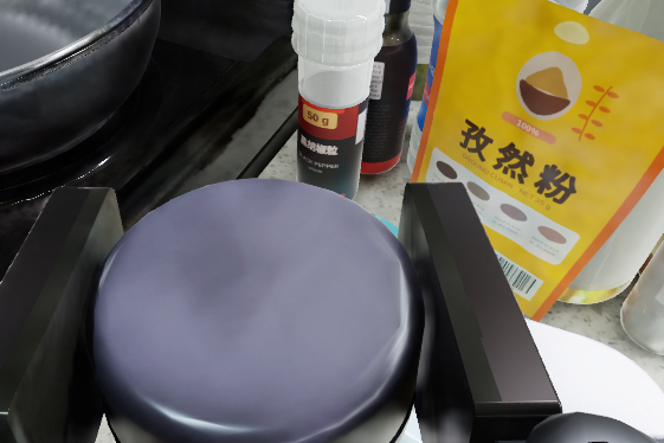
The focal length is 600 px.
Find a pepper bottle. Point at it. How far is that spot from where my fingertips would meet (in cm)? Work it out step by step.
Where the fingertips would meet: at (263, 233), depth ≈ 8.7 cm
Pepper bottle: at (336, 114), depth ≈ 34.2 cm
Forward = object depth - fingertip depth = 34.2 - 8.7 = 25.5 cm
Right of the fingertips ≈ 3.3 cm
Down from the fingertips ≈ -5.7 cm
Straight-line distance = √(forward² + right² + down²) = √(25.5² + 3.3² + (-5.7)²) = 26.3 cm
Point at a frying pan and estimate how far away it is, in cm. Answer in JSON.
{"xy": [23, 134], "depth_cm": 30.4}
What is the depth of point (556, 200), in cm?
29.0
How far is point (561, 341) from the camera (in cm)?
5.9
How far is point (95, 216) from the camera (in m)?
0.073
